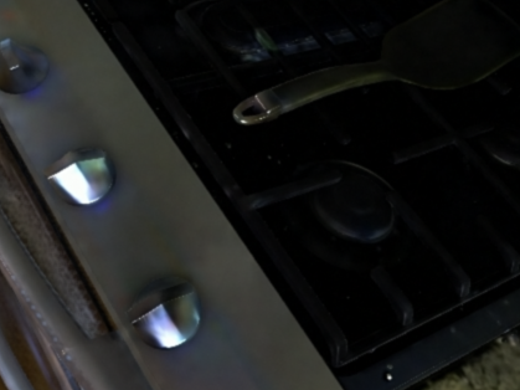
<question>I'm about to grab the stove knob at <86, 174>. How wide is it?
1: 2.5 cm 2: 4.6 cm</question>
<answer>2: 4.6 cm</answer>
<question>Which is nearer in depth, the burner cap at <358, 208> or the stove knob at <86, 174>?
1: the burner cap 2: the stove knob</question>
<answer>2: the stove knob</answer>
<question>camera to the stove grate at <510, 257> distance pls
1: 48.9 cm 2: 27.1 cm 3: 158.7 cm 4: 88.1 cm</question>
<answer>1: 48.9 cm</answer>
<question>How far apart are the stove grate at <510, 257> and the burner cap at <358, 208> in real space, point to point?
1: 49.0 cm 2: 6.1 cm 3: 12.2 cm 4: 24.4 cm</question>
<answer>3: 12.2 cm</answer>
